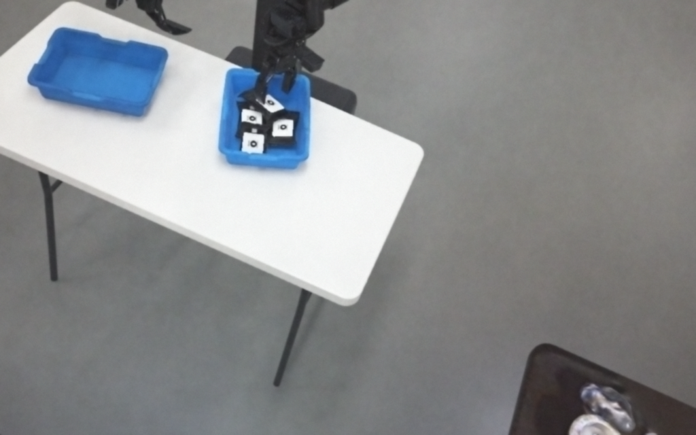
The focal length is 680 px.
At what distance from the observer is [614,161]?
3231mm

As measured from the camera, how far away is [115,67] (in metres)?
1.948

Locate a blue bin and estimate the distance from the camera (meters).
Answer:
(90, 78), 1.907 meters

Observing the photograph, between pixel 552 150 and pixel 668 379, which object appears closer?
pixel 668 379

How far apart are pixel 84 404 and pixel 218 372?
0.425 m

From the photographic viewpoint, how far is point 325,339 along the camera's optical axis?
241.5 cm

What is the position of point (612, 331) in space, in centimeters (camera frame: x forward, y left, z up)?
(265.9, -104.1, -44.8)

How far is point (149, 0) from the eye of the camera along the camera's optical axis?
1.714 metres

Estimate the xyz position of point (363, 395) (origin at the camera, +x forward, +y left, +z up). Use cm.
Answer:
(231.8, -5.2, -61.2)

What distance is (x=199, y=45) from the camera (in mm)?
3179

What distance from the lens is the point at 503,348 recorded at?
2.526 metres

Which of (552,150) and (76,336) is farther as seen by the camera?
(552,150)

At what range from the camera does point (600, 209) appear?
119.31 inches

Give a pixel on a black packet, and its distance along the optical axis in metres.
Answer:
[279, 111], 1.894 metres

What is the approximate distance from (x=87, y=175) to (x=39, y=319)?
2.633ft

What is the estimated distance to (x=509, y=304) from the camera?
2.646 m

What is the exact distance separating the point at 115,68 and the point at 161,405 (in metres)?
1.060

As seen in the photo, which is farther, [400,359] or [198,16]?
[198,16]

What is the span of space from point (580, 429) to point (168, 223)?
1.093 meters
